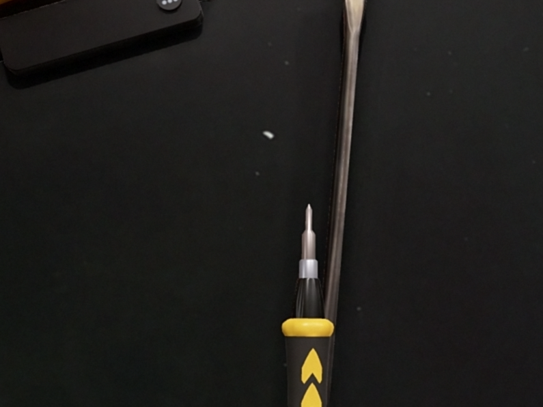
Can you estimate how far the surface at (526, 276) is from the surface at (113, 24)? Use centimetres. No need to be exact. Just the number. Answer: 18
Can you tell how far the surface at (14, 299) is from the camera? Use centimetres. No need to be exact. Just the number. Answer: 27
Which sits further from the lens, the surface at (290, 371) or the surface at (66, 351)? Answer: surface at (66, 351)
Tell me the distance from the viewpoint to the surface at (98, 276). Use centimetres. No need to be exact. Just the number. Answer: 27
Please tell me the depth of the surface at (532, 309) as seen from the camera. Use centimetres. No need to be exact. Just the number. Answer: 26
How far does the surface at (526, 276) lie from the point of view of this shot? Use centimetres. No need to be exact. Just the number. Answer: 26
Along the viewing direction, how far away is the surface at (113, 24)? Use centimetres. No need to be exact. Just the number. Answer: 28
